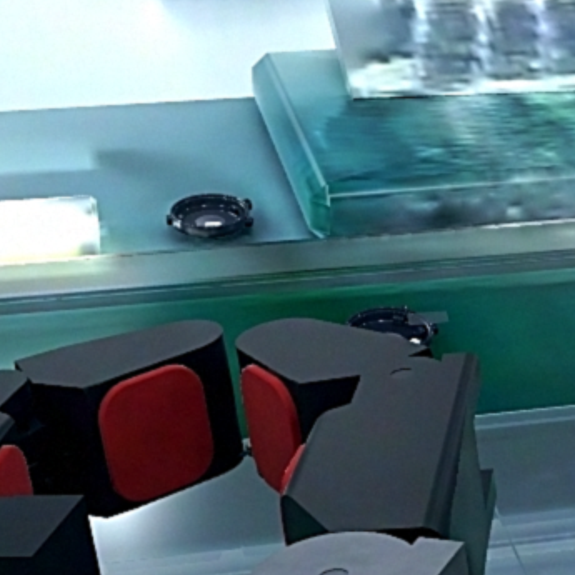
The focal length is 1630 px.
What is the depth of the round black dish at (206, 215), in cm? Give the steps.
Actual size ≈ 4.7 cm
Edge pixels: (167, 215), (250, 215)
Size in pixels = 250 - 167 = 83 px
Distance from the camera = focal length · actual size / size in pixels = 1630 · 4.7 / 83 = 92.3 cm
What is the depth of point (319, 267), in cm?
88.0
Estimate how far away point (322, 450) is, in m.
0.362
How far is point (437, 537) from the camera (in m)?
0.322
